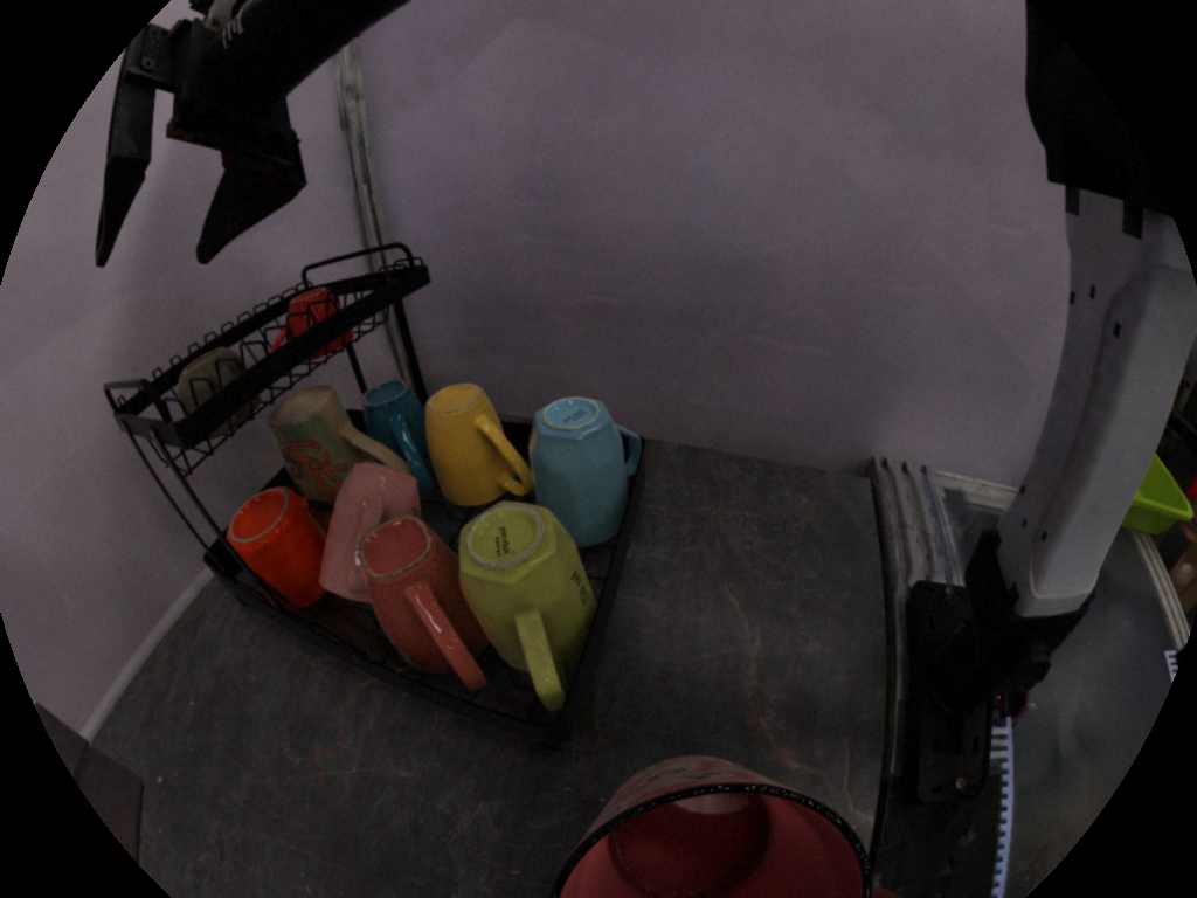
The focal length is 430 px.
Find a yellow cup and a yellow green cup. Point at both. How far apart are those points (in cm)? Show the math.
Yellow cup: at (472, 451), depth ≈ 37.9 cm
Yellow green cup: at (530, 627), depth ≈ 22.1 cm
Difference across the image ≈ 12.3 cm
Depth difference = 37.9 − 22.1 = 15.8 cm
Straight-line distance = √(difference across the image² + depth difference²) = √(12.3² + 15.8²) = 20.0 cm
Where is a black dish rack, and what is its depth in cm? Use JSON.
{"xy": [285, 361], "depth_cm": 21.3}
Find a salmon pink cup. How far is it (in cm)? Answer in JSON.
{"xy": [403, 574], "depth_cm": 22.6}
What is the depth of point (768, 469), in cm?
46.9
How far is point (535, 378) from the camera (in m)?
0.608
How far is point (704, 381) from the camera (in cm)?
51.3
